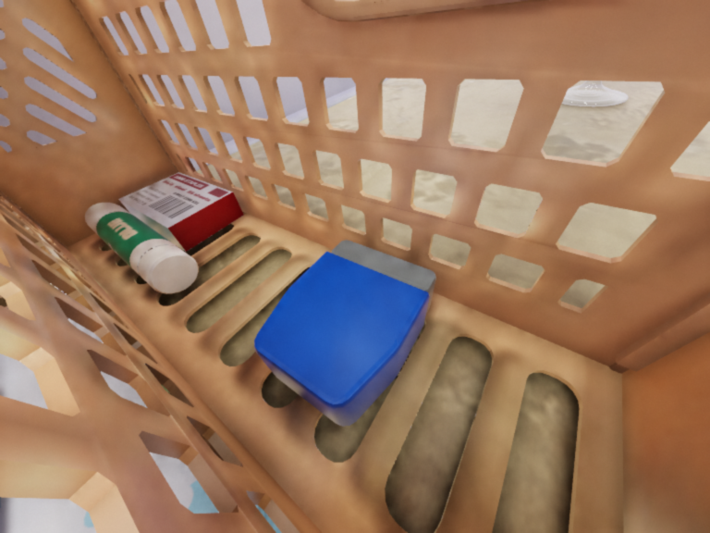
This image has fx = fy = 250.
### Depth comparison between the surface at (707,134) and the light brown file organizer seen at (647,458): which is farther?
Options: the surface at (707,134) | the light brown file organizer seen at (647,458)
the surface at (707,134)

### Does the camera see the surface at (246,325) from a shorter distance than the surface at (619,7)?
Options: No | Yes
No

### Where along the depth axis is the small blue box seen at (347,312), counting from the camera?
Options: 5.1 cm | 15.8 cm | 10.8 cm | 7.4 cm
7.4 cm

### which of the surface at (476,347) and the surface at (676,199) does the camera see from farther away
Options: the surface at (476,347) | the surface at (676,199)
the surface at (476,347)

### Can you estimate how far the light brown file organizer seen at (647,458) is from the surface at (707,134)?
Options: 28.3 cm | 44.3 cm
28.3 cm

